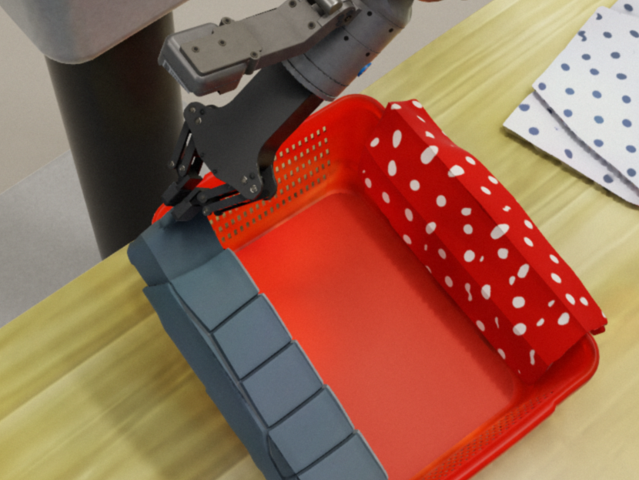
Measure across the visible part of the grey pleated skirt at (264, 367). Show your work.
True size: about 8.4 cm
Endpoints: (214, 402), (299, 344)
Apparent size = sqrt((299 - 214)^2 + (402 - 344)^2) = 103 px
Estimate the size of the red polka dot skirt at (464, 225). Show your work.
True size: about 26.8 cm
Endpoints: (378, 122), (568, 349)
Apparent size = sqrt((568 - 378)^2 + (349 - 122)^2) = 296 px
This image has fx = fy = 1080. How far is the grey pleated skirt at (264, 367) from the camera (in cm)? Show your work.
Depth = focal length * true size / apparent size = 1080 * 8.4 / 103 = 88.1 cm
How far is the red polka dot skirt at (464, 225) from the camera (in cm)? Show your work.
Depth = focal length * true size / apparent size = 1080 * 26.8 / 296 = 97.8 cm
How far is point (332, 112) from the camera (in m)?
1.05
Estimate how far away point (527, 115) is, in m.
1.15
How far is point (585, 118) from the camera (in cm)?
114.1
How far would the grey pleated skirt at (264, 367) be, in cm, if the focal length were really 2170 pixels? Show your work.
Depth = focal length * true size / apparent size = 2170 * 8.4 / 103 = 177.0 cm
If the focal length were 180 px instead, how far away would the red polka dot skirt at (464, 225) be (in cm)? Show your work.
Depth = focal length * true size / apparent size = 180 * 26.8 / 296 = 16.3 cm
